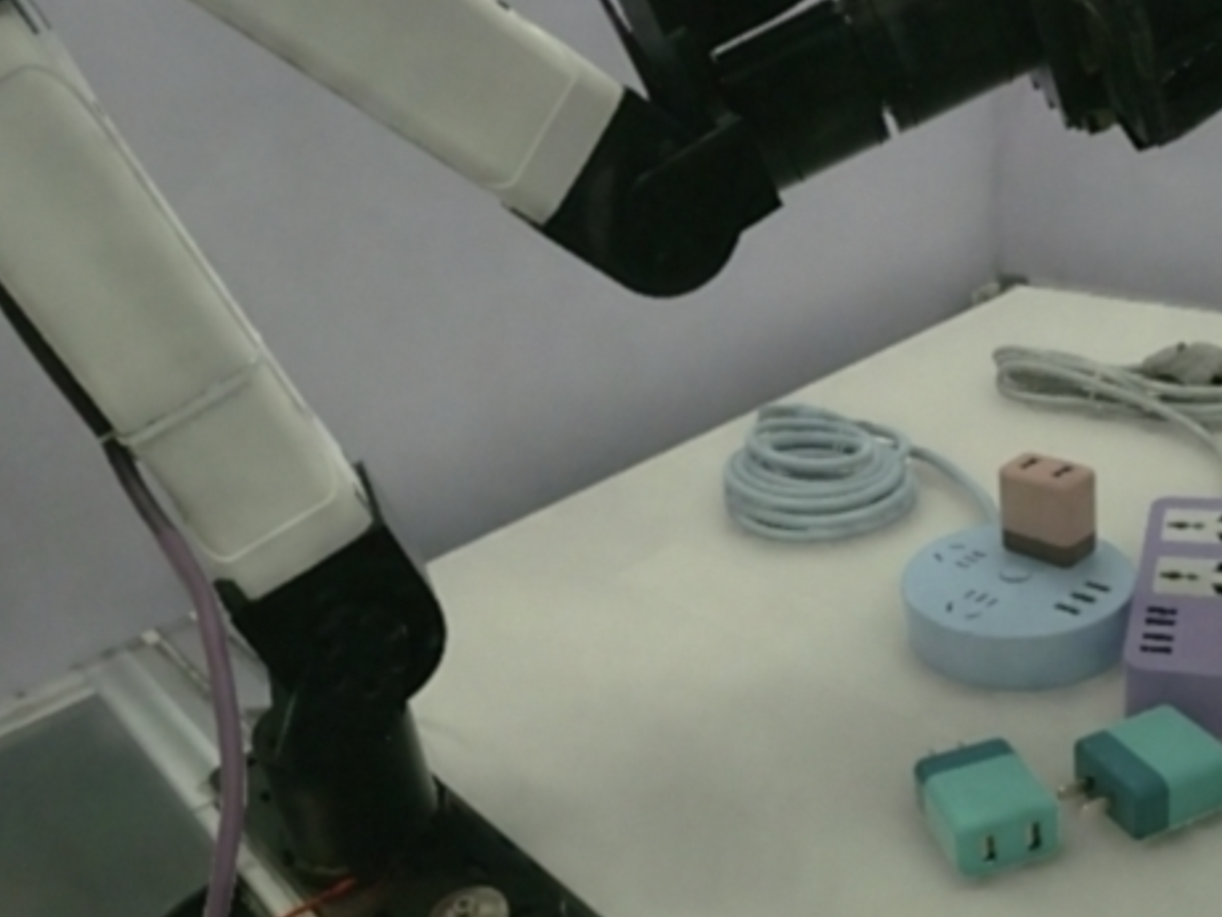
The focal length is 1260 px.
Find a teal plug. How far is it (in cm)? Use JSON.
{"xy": [1000, 825], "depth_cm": 46.1}
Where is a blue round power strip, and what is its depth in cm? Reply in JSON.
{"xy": [1003, 597], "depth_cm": 58.7}
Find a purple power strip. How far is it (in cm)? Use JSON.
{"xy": [1207, 685], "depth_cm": 51.2}
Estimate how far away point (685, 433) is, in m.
0.977
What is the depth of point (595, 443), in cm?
92.4
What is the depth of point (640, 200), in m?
0.424
